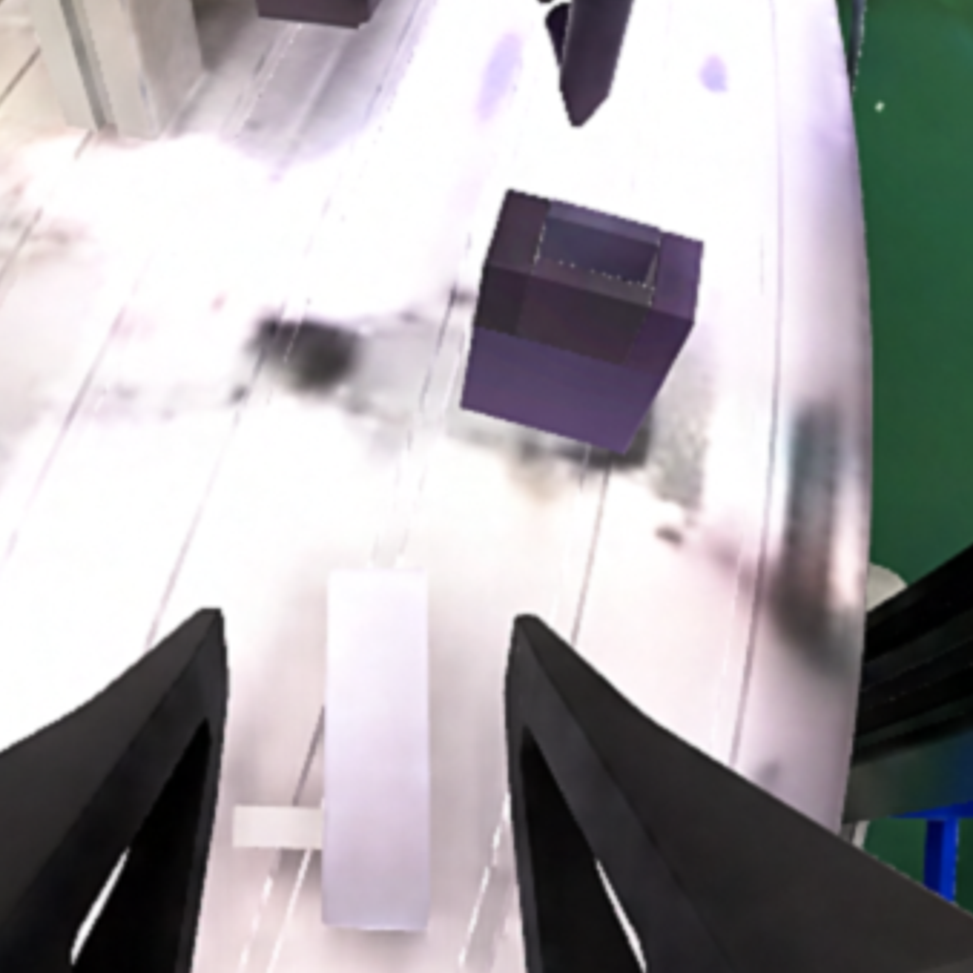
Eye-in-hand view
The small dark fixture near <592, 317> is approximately 36 millimetres in width.
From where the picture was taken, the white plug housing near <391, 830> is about 111 millimetres away.
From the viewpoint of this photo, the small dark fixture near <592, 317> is 145 millimetres away.
